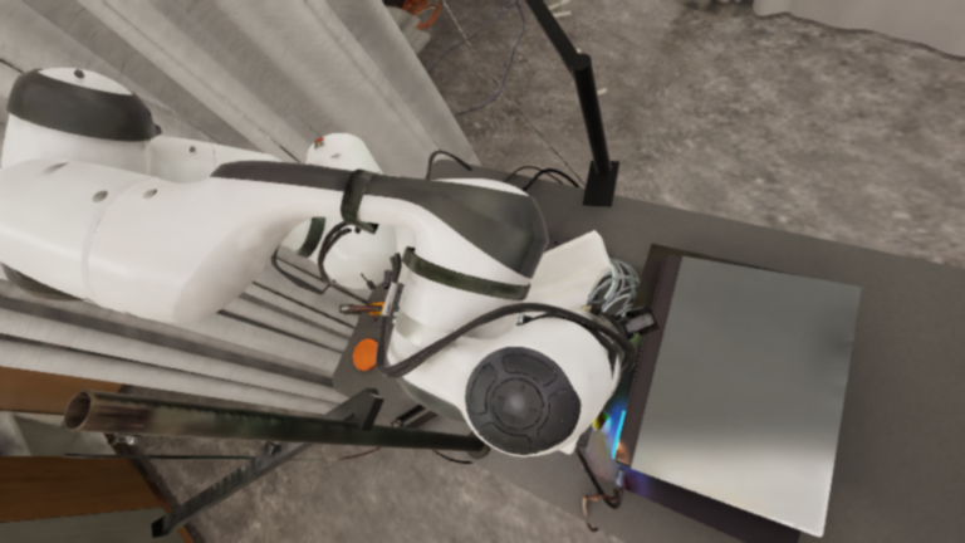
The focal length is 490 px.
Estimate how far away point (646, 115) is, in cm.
208.4
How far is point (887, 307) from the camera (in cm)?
79.4
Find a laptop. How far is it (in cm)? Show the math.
Pixel: (765, 380)
Edge pixels: (716, 500), (756, 269)
Apparent span = sqrt((756 - 716)^2 + (500 - 269)^2) = 234 px
True span: about 33.8 cm
Depth = focal length * true span / apparent span = 490 * 33.8 / 234 = 70.8 cm
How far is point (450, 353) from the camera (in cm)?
34.0
